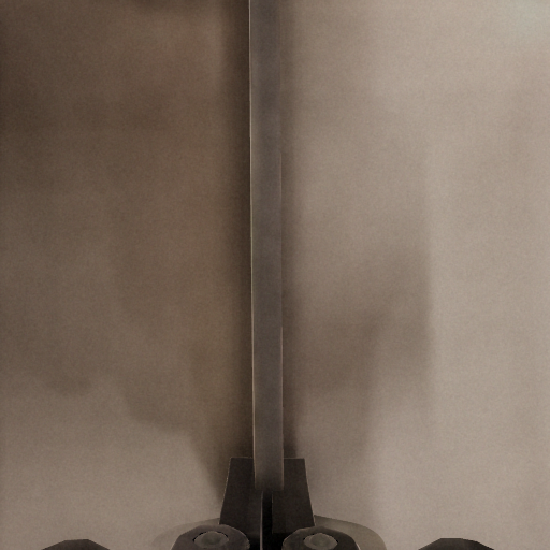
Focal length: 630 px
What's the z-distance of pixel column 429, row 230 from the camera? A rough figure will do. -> 14 centimeters.
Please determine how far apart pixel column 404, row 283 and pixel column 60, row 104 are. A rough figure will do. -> 9 centimeters.
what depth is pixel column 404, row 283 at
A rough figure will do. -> 14 centimeters.
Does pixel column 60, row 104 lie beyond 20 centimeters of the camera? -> No.
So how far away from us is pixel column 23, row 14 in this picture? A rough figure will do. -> 14 centimeters.
